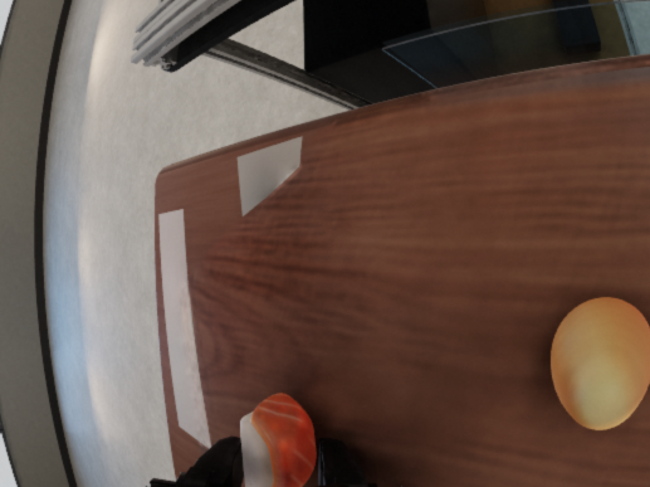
Should the TCP slide left or right to align with pixel [352, 47]? right
Left or right: which way must the jaws travel to line up with pixel [210, 25]? left
Pixel [308, 49] within 200mm of the fingers' ends? Write 1 for yes and 0 for no. 0
Pixel [352, 47]: does the gripper go up or down in its camera picture to point straight at it? up
Identify whether the end effector should move up or down in the wrist image to point at pixel [210, 25]. up
